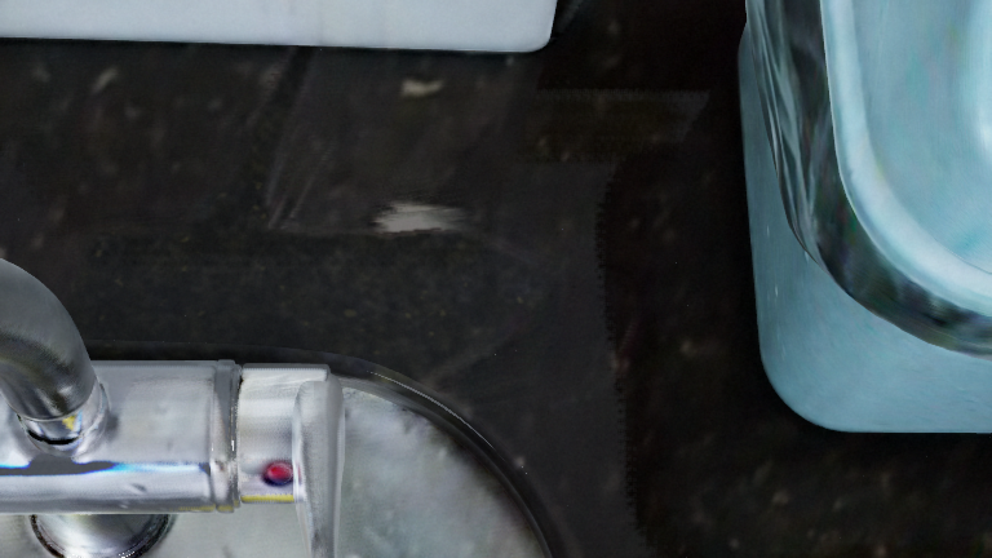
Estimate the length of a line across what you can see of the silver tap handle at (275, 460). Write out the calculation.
Physical size ~ 3.5 cm
Endpoints: (237, 460), (344, 460)
Size in pixels = 344 - 237 = 107 px
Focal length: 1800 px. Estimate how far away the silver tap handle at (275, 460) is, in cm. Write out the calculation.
Distance from the camera = focal length * physical size / size in pixels = 1800 * 3.5 / 107 = 58.9 cm
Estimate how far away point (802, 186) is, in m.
0.525
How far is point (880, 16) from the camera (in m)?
0.490
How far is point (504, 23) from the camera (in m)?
0.694
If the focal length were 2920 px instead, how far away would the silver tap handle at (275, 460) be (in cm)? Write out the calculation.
Distance from the camera = focal length * physical size / size in pixels = 2920 * 3.5 / 107 = 95.5 cm
